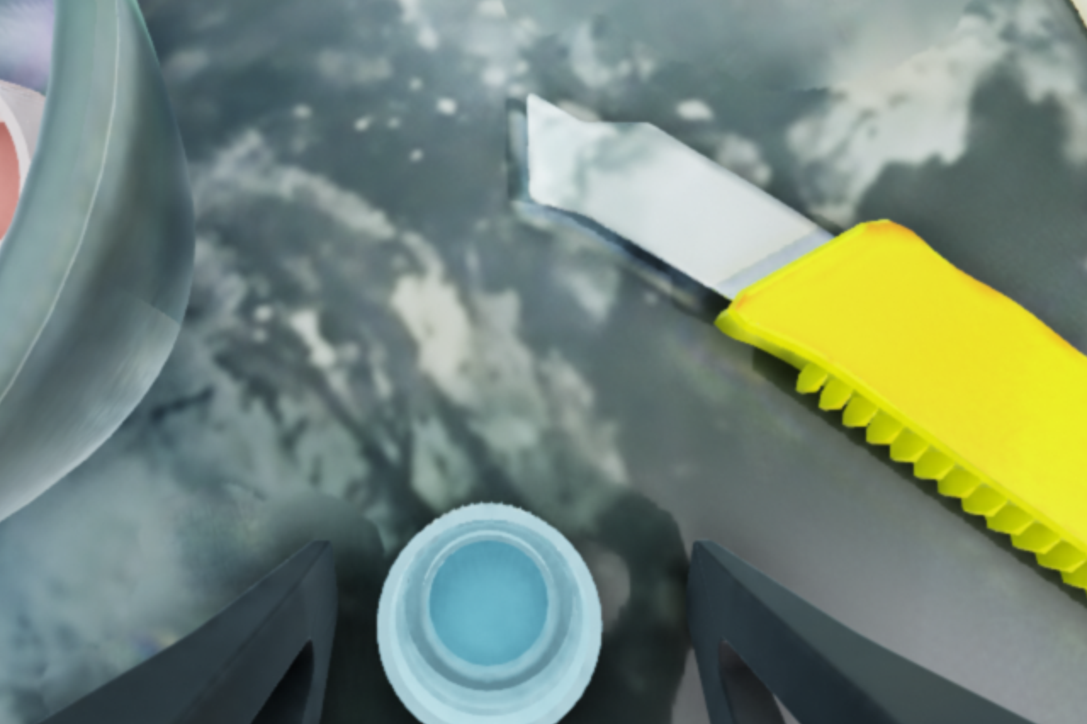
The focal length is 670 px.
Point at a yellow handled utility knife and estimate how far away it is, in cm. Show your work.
Pixel: (931, 388)
Edge pixels: (810, 392), (920, 237)
Size in pixels = √((920 - 810)² + (392 - 237)²) = 190 px
Actual size ≈ 3.1 cm
Depth = focal length × actual size / size in pixels = 670 × 3.1 / 190 = 10.9 cm
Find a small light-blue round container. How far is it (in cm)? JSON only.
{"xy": [459, 651], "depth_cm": 10.5}
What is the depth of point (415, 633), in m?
0.106
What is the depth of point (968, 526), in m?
0.112
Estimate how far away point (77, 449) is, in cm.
8.0
